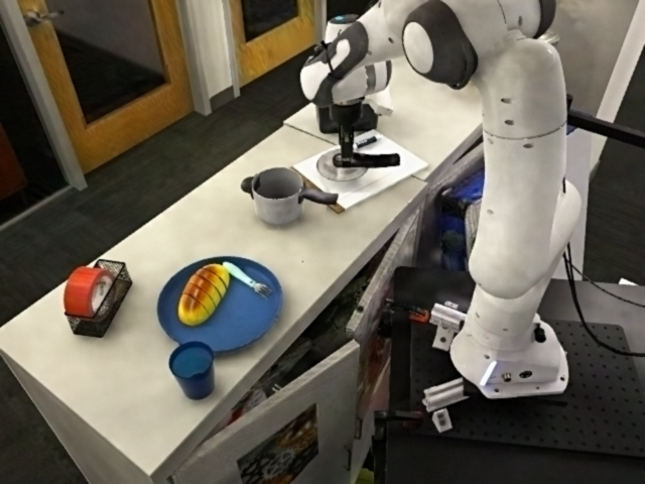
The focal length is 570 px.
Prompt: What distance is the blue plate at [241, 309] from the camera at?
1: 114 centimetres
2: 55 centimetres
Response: 1: 114 centimetres

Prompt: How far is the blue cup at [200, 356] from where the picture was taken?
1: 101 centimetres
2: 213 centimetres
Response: 1: 101 centimetres

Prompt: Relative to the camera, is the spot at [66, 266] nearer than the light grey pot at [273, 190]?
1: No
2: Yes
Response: 1: No

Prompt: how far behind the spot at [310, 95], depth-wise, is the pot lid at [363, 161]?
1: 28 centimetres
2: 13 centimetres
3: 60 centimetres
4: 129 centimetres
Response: 1: 28 centimetres

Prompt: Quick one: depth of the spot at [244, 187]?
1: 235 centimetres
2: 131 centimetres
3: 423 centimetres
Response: 2: 131 centimetres

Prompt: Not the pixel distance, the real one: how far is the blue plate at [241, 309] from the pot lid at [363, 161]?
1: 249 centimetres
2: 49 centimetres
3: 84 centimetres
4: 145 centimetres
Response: 2: 49 centimetres

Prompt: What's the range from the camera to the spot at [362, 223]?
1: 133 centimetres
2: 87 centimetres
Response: 1: 133 centimetres

